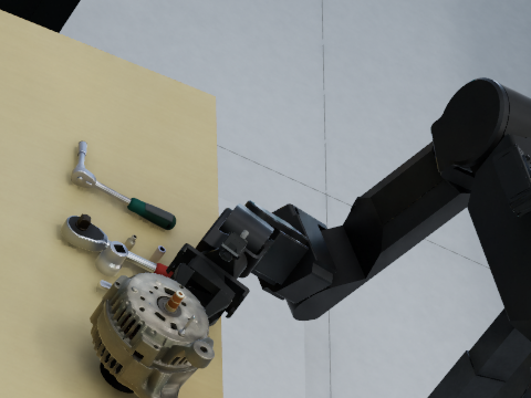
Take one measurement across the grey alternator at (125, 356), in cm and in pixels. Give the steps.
Actual size ≈ 13.3 cm
Edges: (90, 331), (178, 394)
Size in the image = √((178 - 90)² + (394 - 331)²) = 108 px
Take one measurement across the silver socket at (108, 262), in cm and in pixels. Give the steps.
Actual size ≈ 4.6 cm
Edges: (101, 273), (122, 244)
Size in the image = √((122 - 101)² + (273 - 244)²) = 36 px
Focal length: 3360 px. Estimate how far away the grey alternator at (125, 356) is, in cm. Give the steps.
Distance = focal length · actual size / size in the image = 3360 · 13.3 / 108 = 413.8 cm
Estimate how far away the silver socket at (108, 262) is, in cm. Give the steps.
Distance = focal length · actual size / size in the image = 3360 · 4.6 / 36 = 429.3 cm
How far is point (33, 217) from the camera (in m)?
4.306
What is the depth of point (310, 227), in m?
4.514
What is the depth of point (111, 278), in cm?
429.8
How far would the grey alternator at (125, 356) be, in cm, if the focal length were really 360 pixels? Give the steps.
Distance = focal length · actual size / size in the image = 360 · 13.3 / 108 = 44.3 cm
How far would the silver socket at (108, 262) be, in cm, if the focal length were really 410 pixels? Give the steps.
Distance = focal length · actual size / size in the image = 410 · 4.6 / 36 = 52.4 cm
